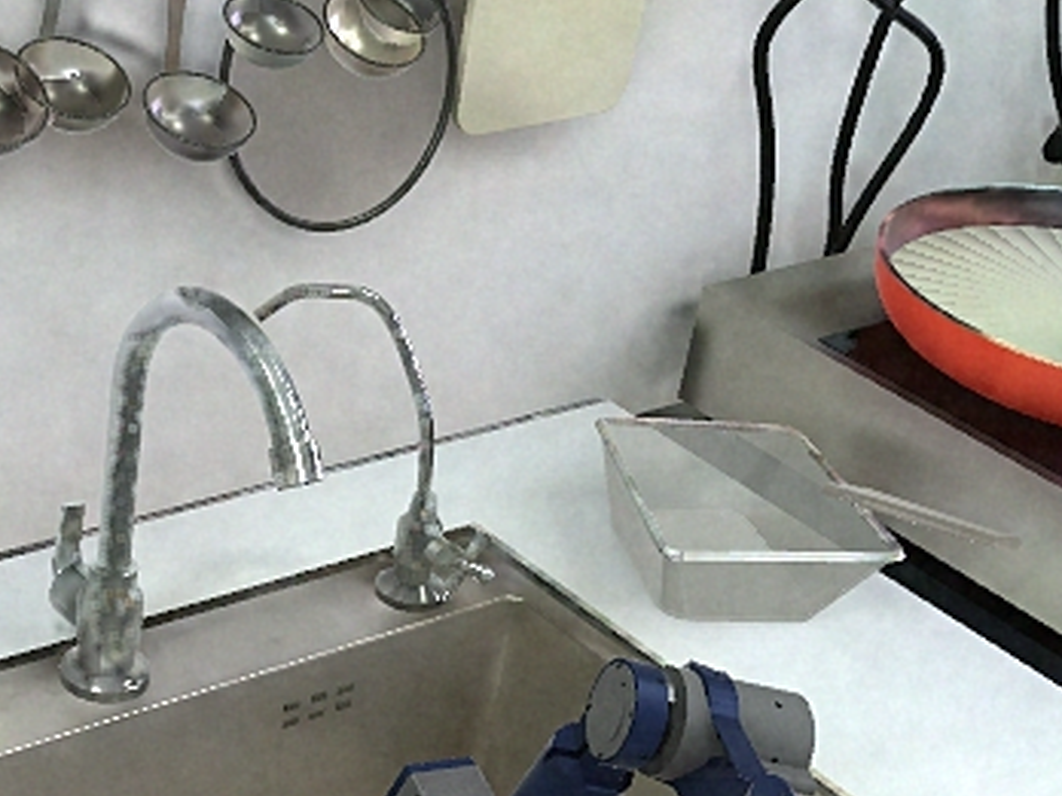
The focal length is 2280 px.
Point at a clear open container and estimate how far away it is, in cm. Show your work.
Location: (776, 529)
Edge pixels: (610, 516), (1019, 537)
Apparent span = √((1019 - 610)² + (537 - 516)²) = 410 px
True span ≈ 25.5 cm
Depth = focal length × true span / apparent span = 2280 × 25.5 / 410 = 141.8 cm
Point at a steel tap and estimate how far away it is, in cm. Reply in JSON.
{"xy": [111, 593], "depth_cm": 125.7}
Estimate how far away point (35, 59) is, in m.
1.219
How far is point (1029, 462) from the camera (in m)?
1.415
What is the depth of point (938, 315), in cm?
145.2
